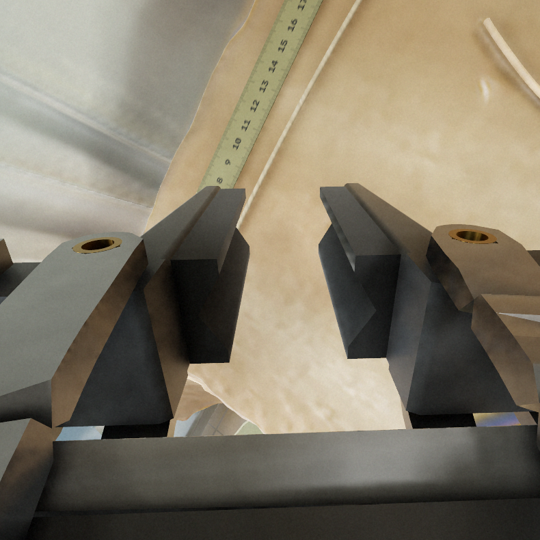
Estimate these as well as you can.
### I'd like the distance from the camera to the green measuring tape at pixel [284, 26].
Roughly 6.6 in.

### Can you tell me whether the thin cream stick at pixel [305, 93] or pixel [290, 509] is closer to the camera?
The nearer one is pixel [290, 509].

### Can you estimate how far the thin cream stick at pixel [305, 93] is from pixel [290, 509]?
Roughly 6.7 in in a straight line.

